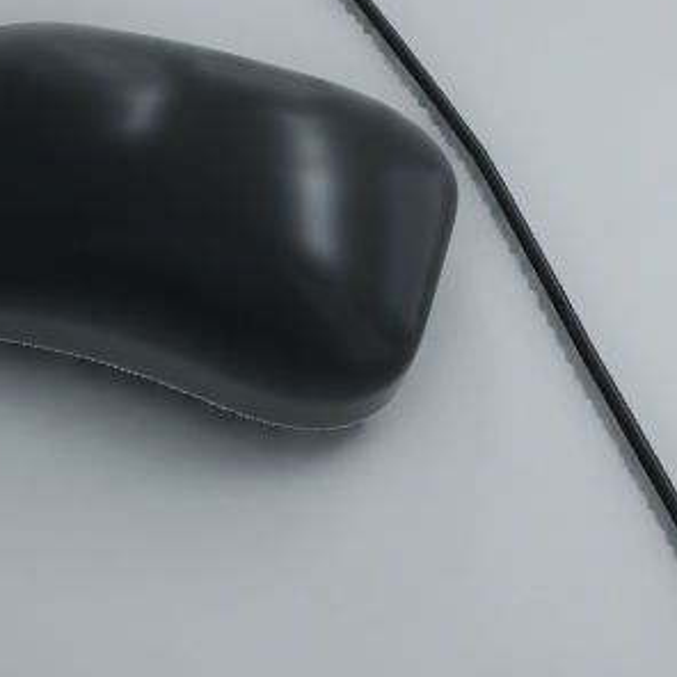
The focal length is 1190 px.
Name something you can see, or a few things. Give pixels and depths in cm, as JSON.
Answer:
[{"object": "mouse", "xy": [218, 287], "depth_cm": 18.2}]

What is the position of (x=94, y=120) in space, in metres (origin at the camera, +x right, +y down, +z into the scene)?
(-0.039, -0.035, 0.189)

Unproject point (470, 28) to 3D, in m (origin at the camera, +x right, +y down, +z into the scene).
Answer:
(0.029, -0.068, 0.258)

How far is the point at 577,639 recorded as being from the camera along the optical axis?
0.20 metres

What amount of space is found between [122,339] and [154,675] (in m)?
0.05

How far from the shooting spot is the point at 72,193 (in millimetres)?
185

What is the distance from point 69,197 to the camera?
184 mm

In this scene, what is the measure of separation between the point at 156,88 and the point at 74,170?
20 millimetres

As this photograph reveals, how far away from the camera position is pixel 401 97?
0.25 meters

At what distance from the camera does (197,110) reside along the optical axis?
190mm

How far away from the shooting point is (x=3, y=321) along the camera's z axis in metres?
0.19

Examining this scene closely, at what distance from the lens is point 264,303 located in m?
0.18

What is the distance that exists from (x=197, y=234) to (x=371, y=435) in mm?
50

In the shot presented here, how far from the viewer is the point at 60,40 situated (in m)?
0.21
